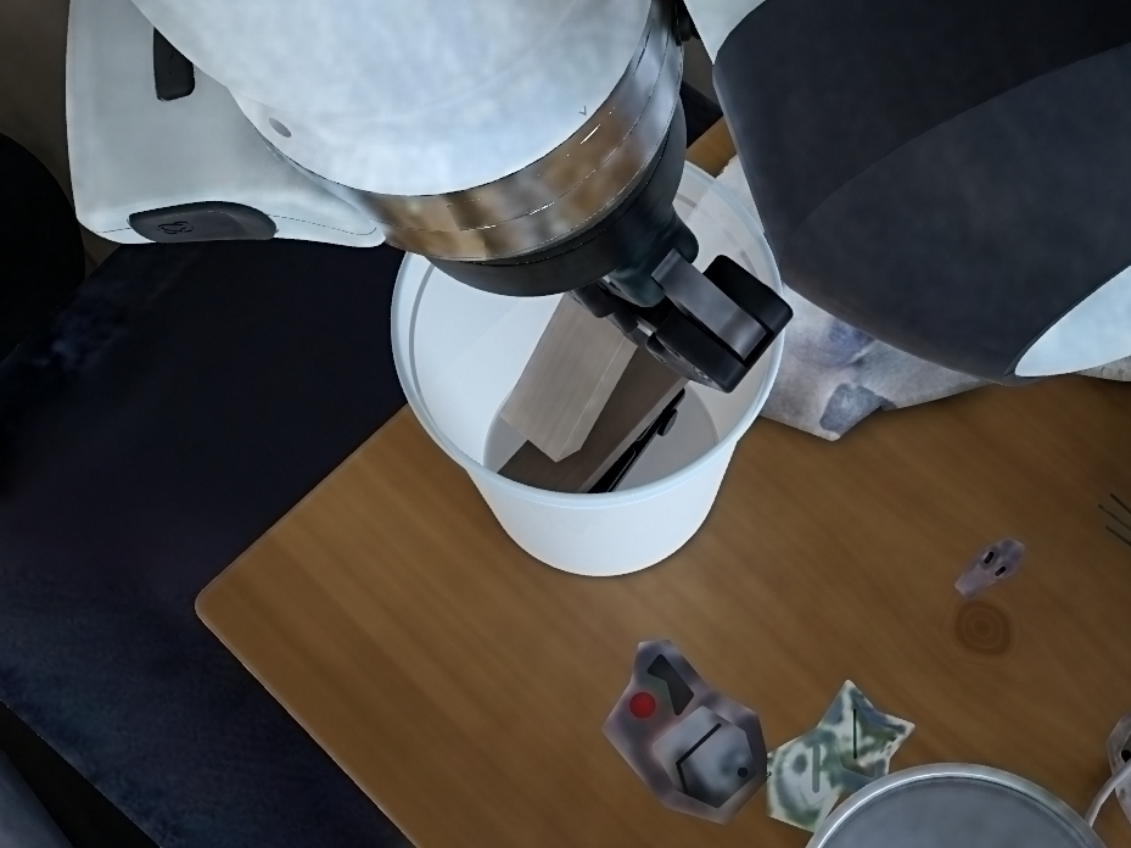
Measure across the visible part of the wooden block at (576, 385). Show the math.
True size: about 2.8 cm
Edge pixels: (528, 359), (606, 402)
Size in pixels = sqrt((606 - 528)^2 + (402 - 359)^2) = 89 px
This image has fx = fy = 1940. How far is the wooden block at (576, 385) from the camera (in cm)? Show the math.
Depth = focal length * true size / size in pixels = 1940 * 2.8 / 89 = 61.0 cm
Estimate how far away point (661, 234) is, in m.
0.464
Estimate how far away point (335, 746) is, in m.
0.660
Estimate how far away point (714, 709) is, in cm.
66.2
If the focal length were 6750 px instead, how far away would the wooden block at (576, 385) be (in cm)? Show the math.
Depth = focal length * true size / size in pixels = 6750 * 2.8 / 89 = 212.4 cm
